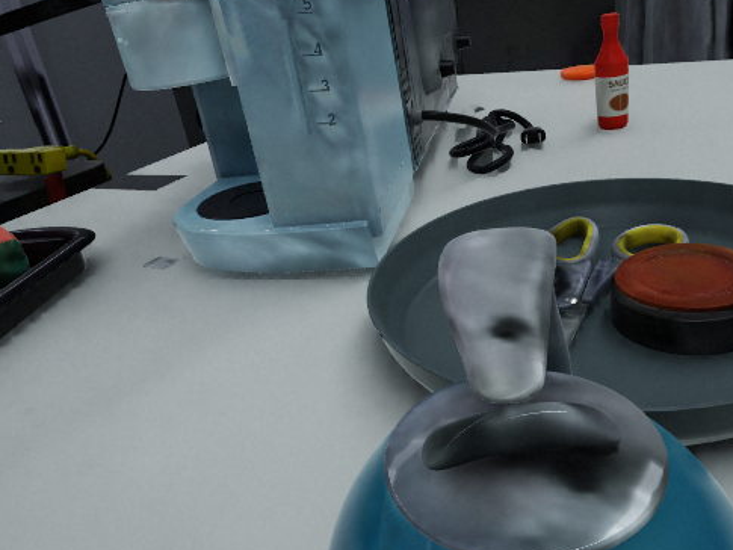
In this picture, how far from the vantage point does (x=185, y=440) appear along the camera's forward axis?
329 mm

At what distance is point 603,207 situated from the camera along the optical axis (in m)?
0.453

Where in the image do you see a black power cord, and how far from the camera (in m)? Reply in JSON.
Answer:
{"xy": [499, 132], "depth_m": 0.667}

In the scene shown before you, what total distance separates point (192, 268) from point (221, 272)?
0.032 meters

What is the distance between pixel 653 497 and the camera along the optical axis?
0.498 feet

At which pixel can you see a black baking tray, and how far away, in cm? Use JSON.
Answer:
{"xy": [35, 289], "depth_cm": 50.1}

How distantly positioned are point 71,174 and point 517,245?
81.4 centimetres

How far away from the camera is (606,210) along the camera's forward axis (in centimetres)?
45.2

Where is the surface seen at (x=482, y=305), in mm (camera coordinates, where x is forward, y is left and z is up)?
(140, -24, -6)

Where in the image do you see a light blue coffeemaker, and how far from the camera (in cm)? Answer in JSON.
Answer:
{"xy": [322, 100], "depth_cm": 40.8}

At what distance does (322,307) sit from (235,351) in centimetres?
6.2

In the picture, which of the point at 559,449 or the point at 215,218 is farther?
the point at 215,218

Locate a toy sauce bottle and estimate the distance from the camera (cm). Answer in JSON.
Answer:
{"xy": [611, 97], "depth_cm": 64.6}

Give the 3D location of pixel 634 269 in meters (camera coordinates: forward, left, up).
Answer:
(0.347, -0.138, 0.003)

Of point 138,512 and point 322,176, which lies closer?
point 138,512

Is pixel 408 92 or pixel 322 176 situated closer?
pixel 322 176

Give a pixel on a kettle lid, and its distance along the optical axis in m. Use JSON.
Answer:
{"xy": [544, 490], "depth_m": 0.156}

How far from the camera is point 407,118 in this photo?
1.750 feet

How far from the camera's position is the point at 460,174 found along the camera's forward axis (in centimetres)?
62.0

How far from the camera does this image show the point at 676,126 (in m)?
0.640

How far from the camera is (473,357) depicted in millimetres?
128

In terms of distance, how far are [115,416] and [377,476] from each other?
0.725ft
